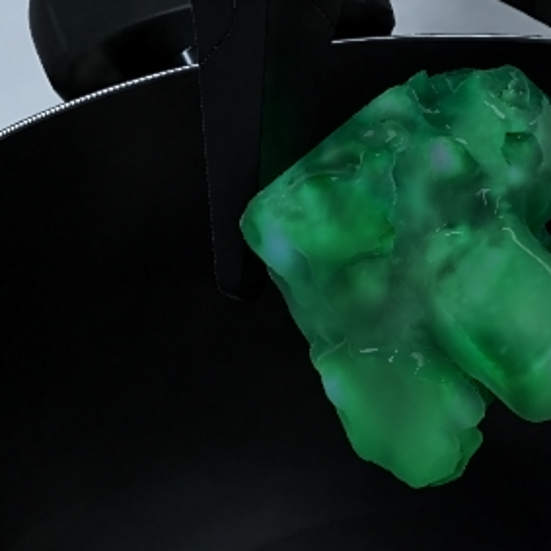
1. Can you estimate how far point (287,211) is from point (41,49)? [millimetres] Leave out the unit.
148
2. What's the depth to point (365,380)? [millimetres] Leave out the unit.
250
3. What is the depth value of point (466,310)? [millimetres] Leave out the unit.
247
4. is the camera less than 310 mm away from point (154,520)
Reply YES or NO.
NO
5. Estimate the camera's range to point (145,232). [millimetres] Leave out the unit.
377
